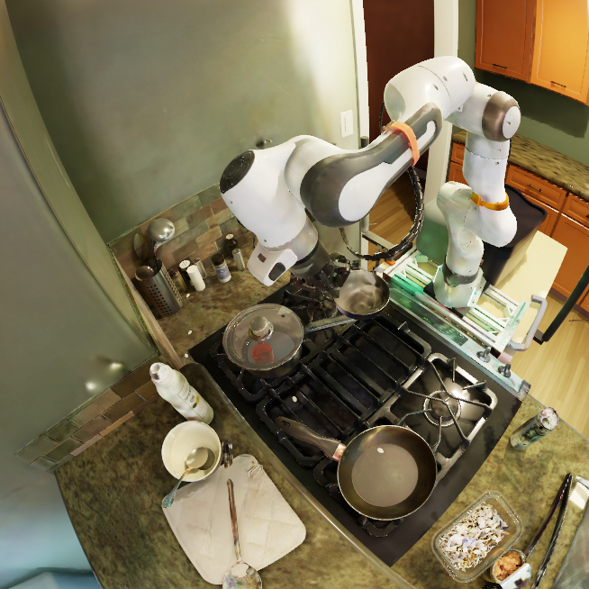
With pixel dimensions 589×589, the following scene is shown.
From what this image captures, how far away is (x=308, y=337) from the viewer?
0.897 metres

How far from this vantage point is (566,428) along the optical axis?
1.847 ft

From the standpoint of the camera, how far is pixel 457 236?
797mm

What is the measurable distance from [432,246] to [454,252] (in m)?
0.263

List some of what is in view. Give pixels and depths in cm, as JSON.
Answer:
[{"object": "white bottle", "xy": [180, 386], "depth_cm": 47.0}, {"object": "cookware", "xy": [257, 350], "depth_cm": 68.5}, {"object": "black pan", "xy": [393, 473], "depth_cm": 55.9}, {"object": "small metal bowl", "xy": [356, 296], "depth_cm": 69.6}, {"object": "grate", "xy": [458, 371], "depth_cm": 72.3}, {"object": "white pot holder", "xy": [193, 513], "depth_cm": 44.9}]

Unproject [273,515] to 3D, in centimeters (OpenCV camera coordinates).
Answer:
(-3.7, 37.1, 44.0)

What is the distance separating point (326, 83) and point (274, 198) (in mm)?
952

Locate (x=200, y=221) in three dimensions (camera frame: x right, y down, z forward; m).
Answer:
(-0.325, -0.251, 1.035)

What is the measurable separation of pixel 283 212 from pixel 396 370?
1.818 ft

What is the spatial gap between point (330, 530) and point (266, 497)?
0.125 m

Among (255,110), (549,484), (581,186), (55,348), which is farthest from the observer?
(581,186)

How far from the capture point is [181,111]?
0.791 m

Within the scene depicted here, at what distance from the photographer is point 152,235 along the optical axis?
874mm

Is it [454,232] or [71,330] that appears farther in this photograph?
[454,232]

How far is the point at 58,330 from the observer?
1.331 ft

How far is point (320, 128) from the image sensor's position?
45.54 inches

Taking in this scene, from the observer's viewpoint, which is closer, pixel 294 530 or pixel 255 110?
pixel 294 530

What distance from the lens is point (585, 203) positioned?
1.282 meters
